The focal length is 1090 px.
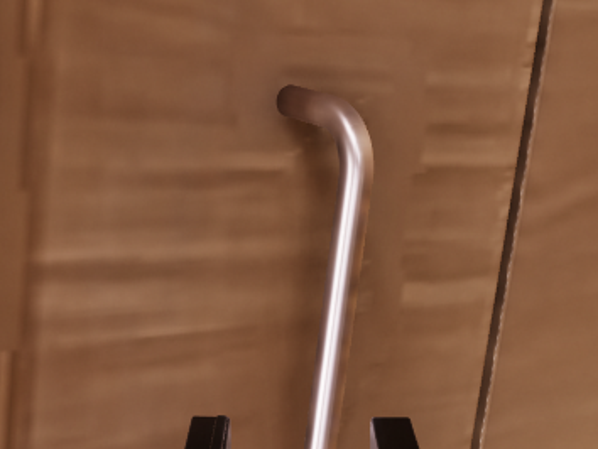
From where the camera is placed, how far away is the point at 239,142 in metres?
0.238

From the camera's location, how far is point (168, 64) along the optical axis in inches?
8.79

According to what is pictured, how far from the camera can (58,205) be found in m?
0.217

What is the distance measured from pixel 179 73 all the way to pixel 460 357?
0.388ft

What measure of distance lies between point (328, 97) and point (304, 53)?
0.018 meters

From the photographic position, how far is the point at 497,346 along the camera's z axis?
302 mm

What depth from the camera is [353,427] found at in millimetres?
279

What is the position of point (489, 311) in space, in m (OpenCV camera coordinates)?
(0.052, 0.024, 0.297)

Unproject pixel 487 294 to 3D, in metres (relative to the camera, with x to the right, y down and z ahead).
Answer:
(0.051, 0.019, 0.295)

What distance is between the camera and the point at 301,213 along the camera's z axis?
0.252m

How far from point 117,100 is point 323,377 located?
0.072m

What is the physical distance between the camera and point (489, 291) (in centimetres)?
29.5

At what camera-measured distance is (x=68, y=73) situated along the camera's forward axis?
0.211 meters

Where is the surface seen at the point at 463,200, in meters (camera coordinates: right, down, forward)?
(0.042, -0.006, 0.281)

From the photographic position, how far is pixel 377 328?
0.275m

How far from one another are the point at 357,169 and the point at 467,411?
10.9 centimetres
